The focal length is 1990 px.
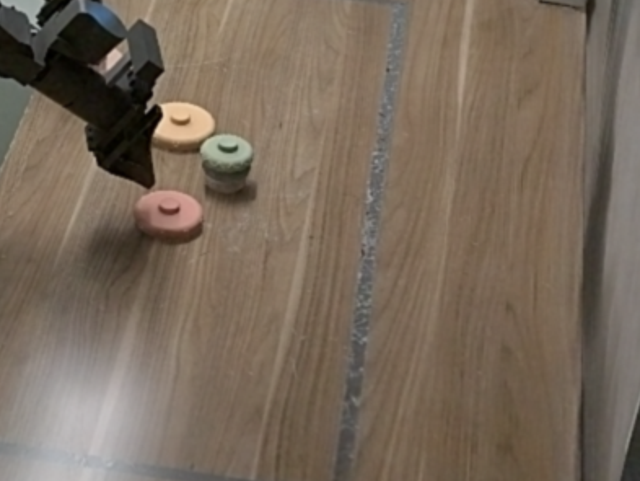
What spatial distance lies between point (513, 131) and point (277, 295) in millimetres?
500

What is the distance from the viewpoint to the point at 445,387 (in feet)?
7.38

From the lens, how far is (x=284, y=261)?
2.40 m

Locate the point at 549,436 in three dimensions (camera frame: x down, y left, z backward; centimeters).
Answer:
(21.6, -25.3, -220.5)

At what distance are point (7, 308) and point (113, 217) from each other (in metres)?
0.22

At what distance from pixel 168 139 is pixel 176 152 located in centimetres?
2.0

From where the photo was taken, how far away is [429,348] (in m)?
2.30

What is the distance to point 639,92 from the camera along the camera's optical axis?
2.04 metres

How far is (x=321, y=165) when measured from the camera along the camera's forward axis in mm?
2567

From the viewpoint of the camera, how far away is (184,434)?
214.3 cm

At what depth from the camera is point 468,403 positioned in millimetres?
2233

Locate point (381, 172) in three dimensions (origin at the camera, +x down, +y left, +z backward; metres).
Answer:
(-0.088, -0.080, -2.570)

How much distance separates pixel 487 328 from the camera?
2341 millimetres

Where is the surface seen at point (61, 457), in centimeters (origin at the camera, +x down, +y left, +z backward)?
(22.9, 27.4, -209.4)

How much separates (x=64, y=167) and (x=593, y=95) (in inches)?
27.99

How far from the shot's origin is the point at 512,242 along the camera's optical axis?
8.138 ft
